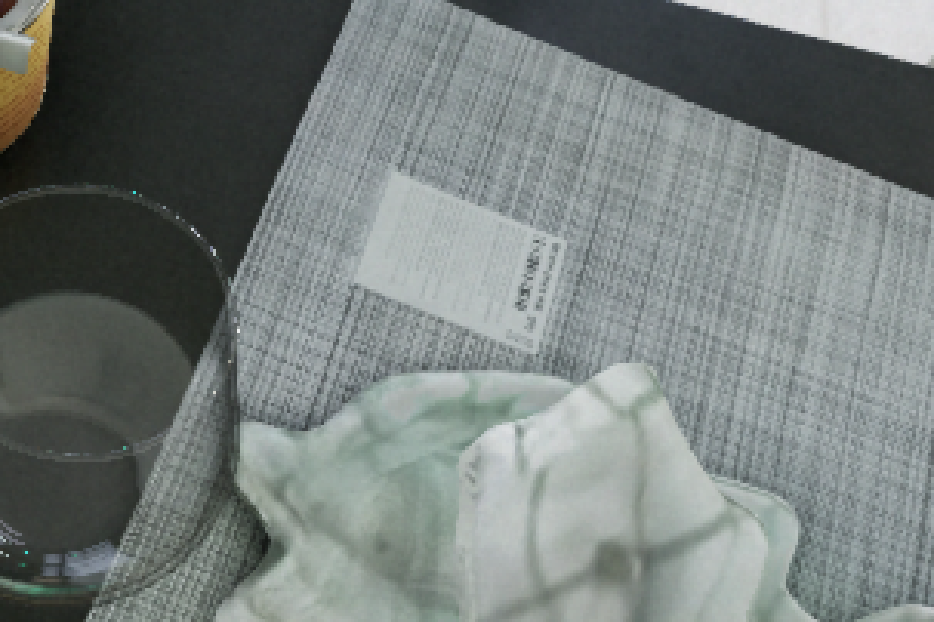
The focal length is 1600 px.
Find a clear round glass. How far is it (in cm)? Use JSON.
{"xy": [66, 429], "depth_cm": 45.2}
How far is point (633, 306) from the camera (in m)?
0.52
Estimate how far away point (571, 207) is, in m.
0.53
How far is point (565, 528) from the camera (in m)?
0.41
